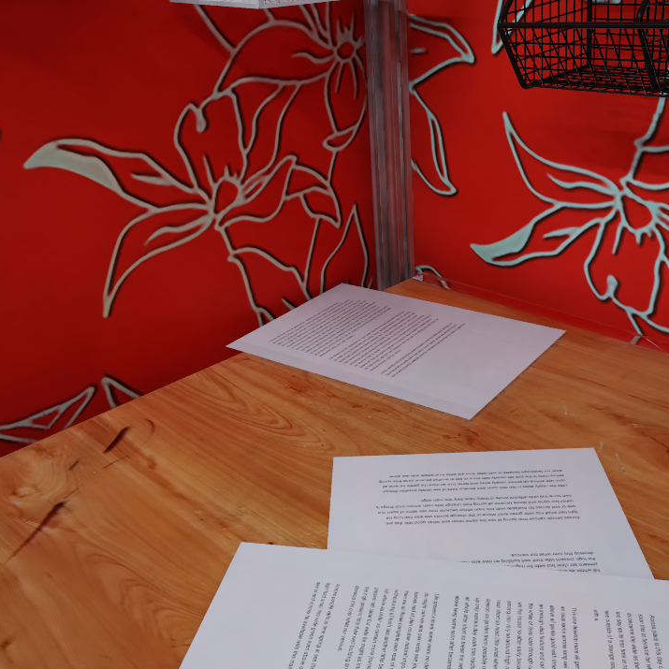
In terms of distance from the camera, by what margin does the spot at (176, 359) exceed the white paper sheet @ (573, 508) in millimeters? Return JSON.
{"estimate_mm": 301}
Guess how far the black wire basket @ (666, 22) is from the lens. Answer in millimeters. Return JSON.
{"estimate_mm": 534}
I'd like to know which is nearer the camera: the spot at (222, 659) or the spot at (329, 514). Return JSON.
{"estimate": "spot at (222, 659)"}
